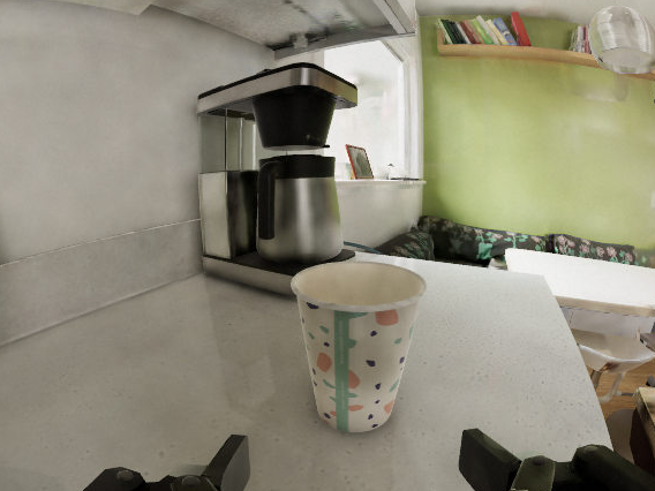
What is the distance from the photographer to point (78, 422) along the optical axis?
166 mm

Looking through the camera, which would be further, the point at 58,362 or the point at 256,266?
the point at 256,266

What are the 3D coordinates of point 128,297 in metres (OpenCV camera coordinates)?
(-0.331, 0.084, 0.433)

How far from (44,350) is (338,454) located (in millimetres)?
367

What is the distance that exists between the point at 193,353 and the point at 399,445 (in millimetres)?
228

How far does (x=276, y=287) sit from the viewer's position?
1.514 ft

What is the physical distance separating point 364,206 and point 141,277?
1015 millimetres

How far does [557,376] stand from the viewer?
224 mm

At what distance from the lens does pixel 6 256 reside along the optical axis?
256 millimetres

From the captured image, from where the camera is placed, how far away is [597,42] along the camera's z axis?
2.403 feet

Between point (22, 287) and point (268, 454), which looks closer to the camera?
point (268, 454)

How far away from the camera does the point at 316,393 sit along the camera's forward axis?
0.668 feet

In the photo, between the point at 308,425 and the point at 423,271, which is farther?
the point at 423,271

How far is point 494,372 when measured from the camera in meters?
0.250

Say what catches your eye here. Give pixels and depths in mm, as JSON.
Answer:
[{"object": "steel coffee carafe", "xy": [299, 201], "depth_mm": 465}, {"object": "white speckled paper cup", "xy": [354, 375], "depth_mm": 175}, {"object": "coffee filter basket", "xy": [278, 122], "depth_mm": 437}]

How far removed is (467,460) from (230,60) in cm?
74.5

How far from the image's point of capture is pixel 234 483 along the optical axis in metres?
0.082

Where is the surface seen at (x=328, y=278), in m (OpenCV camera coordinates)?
(0.000, 0.025, 0.236)
